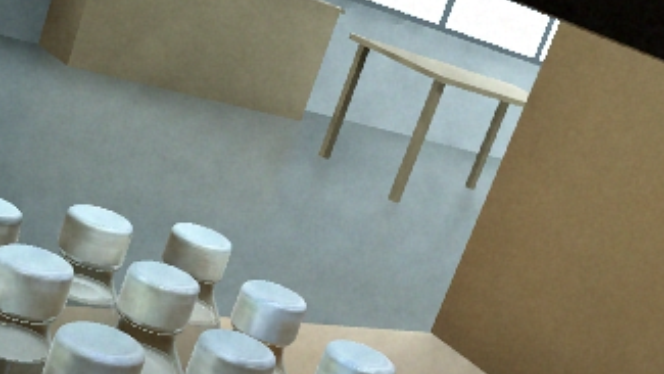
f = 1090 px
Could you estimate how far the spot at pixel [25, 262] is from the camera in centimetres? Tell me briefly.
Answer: Its depth is about 42.2 centimeters.
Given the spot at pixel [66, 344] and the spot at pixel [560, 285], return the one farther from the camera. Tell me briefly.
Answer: The spot at pixel [560, 285], it's more distant.
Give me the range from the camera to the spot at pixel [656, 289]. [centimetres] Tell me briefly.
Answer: Close to 102.0 centimeters.
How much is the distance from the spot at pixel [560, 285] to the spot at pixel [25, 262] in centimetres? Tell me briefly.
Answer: Roughly 77.1 centimeters.
